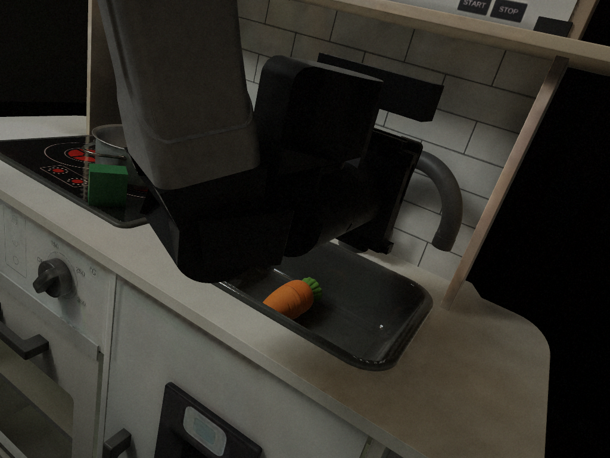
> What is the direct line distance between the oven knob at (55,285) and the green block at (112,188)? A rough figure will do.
0.12 metres
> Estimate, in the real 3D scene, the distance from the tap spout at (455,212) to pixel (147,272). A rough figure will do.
0.30 metres
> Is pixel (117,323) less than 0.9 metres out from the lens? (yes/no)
yes
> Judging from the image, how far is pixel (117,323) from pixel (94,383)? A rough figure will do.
0.11 metres
